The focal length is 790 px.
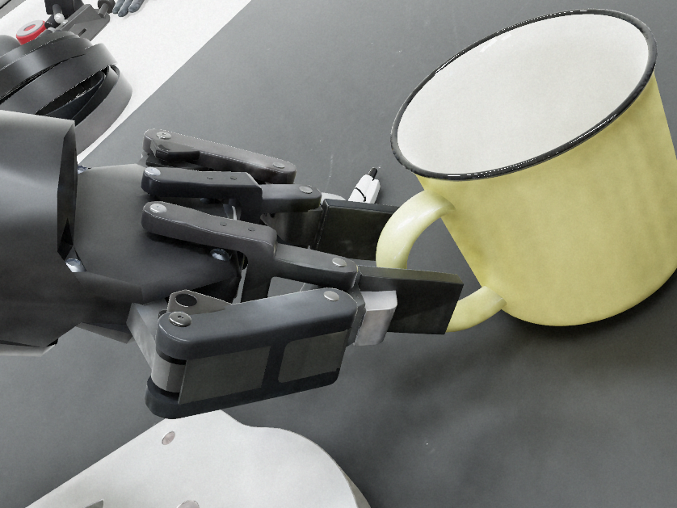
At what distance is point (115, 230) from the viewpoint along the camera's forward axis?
0.236m

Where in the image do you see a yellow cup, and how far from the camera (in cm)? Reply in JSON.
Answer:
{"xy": [552, 235], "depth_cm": 26.7}

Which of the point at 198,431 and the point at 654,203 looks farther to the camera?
the point at 198,431

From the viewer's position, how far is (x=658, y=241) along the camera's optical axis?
0.280 metres

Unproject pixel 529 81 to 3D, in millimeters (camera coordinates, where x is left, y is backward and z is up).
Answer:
(-78, -323, 70)

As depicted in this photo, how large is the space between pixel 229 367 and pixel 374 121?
32.1 centimetres

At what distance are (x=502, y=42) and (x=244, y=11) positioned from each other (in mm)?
543

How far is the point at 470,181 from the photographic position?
0.256 metres

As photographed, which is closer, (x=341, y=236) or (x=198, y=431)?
(x=341, y=236)

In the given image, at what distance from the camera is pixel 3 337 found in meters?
0.224

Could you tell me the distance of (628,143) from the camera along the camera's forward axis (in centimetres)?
25.4

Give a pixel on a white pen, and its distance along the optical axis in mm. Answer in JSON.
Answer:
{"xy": [371, 185], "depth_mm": 435}

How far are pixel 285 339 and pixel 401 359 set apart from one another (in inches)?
5.23

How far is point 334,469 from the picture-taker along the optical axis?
0.285 meters

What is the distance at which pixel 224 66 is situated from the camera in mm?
716

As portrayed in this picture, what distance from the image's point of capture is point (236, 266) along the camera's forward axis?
0.244m

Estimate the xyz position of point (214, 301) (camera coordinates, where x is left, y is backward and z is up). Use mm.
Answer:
(33, -212, -13)

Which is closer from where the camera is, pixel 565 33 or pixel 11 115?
pixel 11 115

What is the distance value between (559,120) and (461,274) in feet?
0.261
